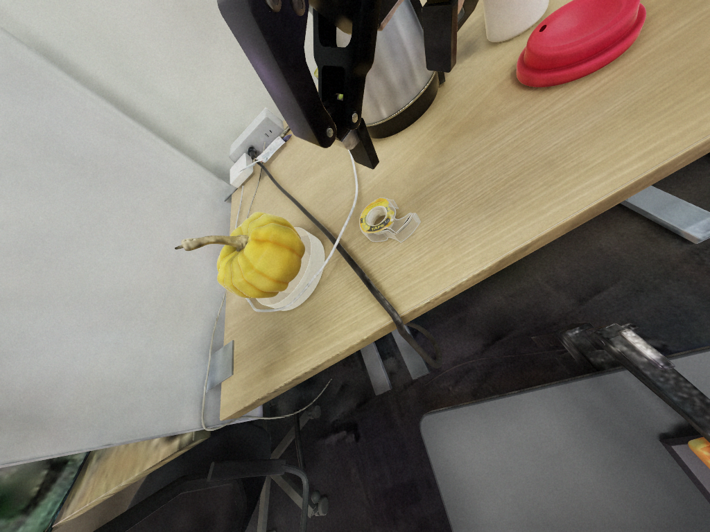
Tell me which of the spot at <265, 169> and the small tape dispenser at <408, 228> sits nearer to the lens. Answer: The small tape dispenser at <408, 228>
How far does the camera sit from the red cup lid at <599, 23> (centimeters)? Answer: 20.0cm
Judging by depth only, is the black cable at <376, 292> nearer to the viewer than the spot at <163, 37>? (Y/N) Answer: Y
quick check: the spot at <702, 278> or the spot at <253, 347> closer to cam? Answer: The spot at <253, 347>
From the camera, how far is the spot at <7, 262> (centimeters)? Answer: 25.7cm
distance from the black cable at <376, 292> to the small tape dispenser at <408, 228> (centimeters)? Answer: 8.3cm
